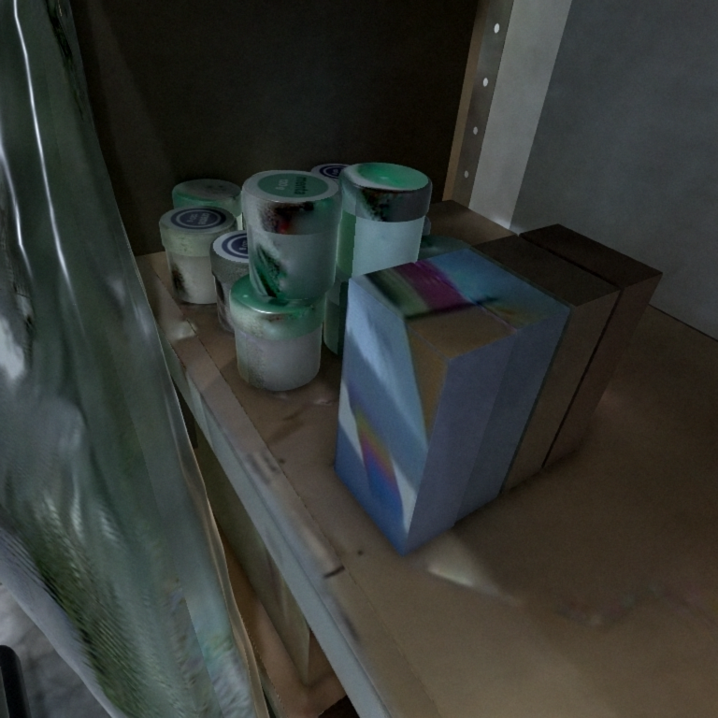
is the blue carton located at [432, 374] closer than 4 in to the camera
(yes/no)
no

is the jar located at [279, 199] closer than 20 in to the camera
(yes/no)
yes

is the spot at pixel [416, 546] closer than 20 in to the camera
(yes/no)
yes

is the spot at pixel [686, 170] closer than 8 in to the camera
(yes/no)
no

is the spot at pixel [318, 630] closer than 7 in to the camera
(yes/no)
no

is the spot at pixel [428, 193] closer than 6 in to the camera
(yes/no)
no

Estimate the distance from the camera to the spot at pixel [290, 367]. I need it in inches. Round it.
13 in

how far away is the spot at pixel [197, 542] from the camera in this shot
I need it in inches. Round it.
12 in

